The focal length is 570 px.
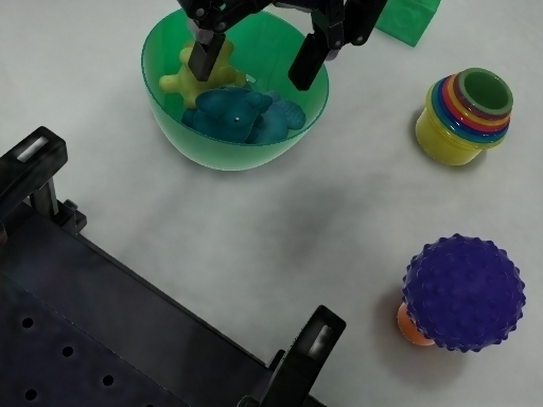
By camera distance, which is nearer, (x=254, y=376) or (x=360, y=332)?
(x=254, y=376)

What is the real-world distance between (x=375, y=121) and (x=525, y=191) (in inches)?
6.58

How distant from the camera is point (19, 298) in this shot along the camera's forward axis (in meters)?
0.296

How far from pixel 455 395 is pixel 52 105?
0.414 m

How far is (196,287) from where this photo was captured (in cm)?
44.8

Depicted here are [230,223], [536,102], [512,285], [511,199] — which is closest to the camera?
[512,285]

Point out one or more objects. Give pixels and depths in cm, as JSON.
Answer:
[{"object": "red stacking cup", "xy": [466, 121], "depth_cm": 51.8}, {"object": "teal stacking cup", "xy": [476, 138], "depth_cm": 52.6}, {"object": "stacked striped cups", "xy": [428, 127], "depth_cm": 55.5}, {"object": "green stacking cup", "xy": [480, 93], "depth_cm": 55.5}, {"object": "purple ball", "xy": [461, 297], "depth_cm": 38.0}]

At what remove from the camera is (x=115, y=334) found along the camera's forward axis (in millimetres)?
311

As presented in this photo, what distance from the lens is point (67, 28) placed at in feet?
1.793

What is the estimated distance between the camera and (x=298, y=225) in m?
0.498

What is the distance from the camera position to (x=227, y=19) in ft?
1.137

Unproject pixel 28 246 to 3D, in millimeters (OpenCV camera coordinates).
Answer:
(-137, 24, 323)

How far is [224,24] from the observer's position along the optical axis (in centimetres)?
34.8

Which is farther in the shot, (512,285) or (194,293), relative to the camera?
(194,293)

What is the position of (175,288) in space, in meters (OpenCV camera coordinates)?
(-0.074, 0.066, 0.444)

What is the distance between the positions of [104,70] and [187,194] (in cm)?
14.9

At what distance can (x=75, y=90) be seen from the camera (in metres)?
0.513

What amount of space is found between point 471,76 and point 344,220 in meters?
0.185
